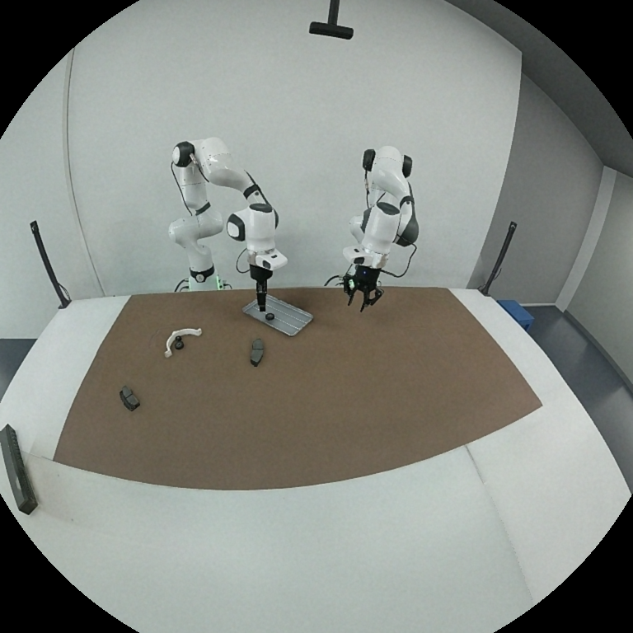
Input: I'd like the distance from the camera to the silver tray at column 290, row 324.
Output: 34.4 inches
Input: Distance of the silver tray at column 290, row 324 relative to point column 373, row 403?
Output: 15.7 inches
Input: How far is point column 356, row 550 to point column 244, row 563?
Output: 8.6 inches
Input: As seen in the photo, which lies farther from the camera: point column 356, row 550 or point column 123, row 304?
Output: point column 123, row 304
